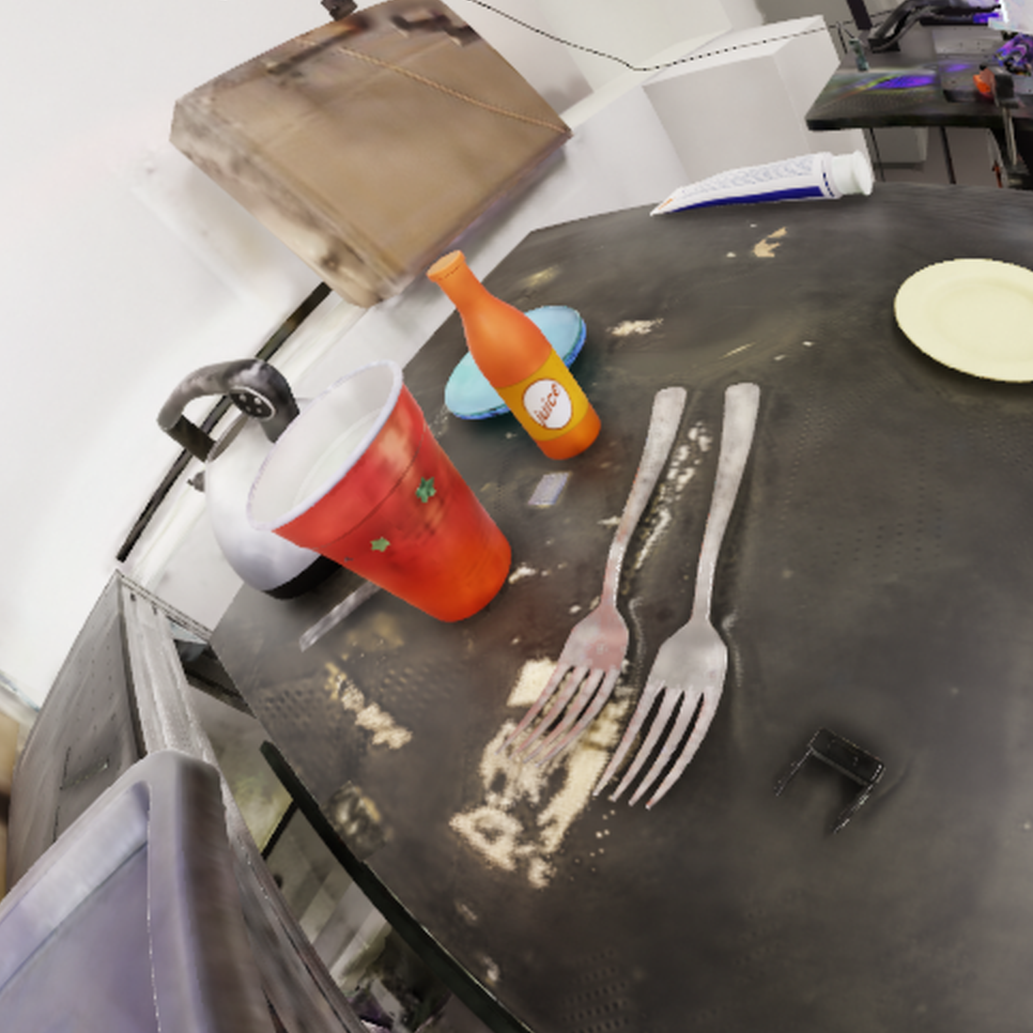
What's the minimum gripper opening that fits around the orange bottle at [510, 356]? Use millimetres. Reply in plain English.
Somewhere near 31 millimeters.
